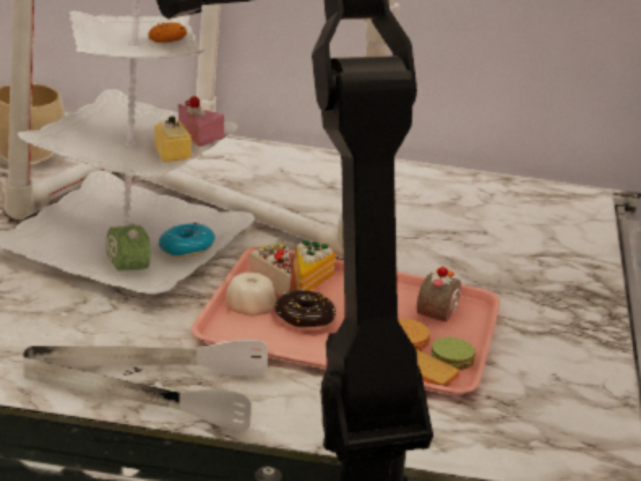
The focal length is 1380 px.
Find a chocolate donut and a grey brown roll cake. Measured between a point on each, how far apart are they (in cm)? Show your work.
Chocolate donut: pixel (317, 312), depth ≈ 151.0 cm
Grey brown roll cake: pixel (442, 304), depth ≈ 154.6 cm
Gap across the image ≈ 13.8 cm
Depth gap = 154.6 - 151.0 = 3.6 cm
Straight-line distance = √(gap across the image² + depth gap²) = √(13.8² + 3.6²) = 14.3 cm
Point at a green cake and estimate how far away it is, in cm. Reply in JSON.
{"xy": [135, 249], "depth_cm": 157.3}
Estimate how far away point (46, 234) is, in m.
1.639
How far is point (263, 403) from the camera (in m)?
1.379
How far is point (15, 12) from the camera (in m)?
1.589
